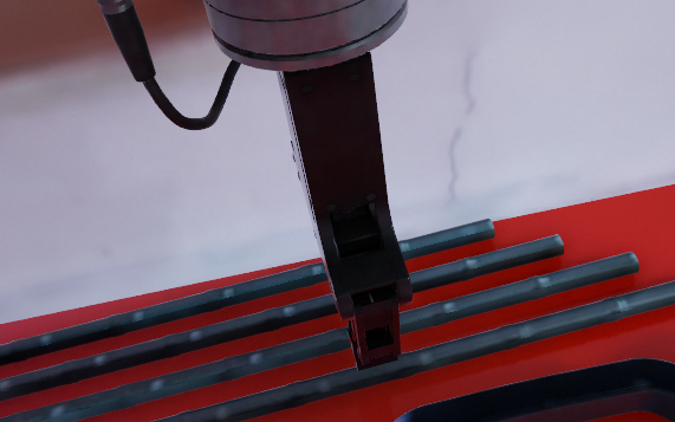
[request] Compare pixel 382,381 with pixel 325,79: which one is closer to the camera? Reply in plain English.
[reply] Pixel 325,79, it seems.
[request] Find the distance between pixel 499,297 and the camera. Reply in plain English.
[reply] Somewhere near 353 mm.
[request] Could you estimate how far pixel 634,315 is from the camera? Reply in plain English.
[reply] Looks like 343 mm.
[request] How far is it from pixel 599,277 over to pixel 461,259? Reply in plain English.
[reply] Approximately 69 mm.
[request] What is the depth value of pixel 599,277? Reply in plain English.
[reply] Approximately 357 mm.
[request] From pixel 499,297, how far is pixel 634,315? Reply in plain English.
[reply] Best guess: 64 mm.
[request] Report the depth value at pixel 285,356. Reply in plain English.
[reply] I'd say 345 mm.
